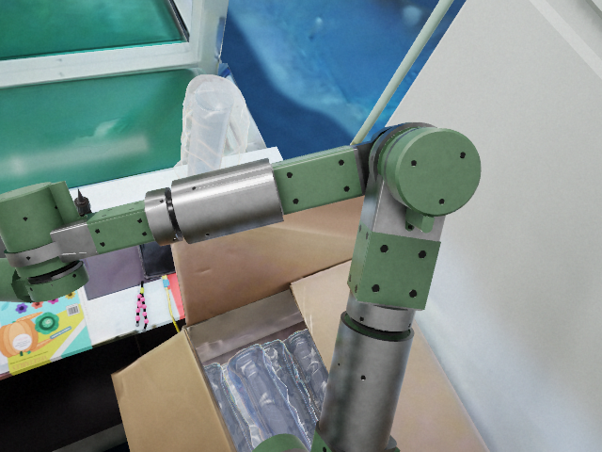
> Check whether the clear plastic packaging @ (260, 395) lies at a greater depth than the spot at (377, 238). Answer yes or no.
yes
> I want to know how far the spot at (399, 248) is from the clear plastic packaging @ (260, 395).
24.6 in
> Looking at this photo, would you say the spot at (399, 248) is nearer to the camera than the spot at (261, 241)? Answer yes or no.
yes
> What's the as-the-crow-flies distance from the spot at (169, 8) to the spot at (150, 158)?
21.3 in
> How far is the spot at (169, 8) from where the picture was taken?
53.5 in
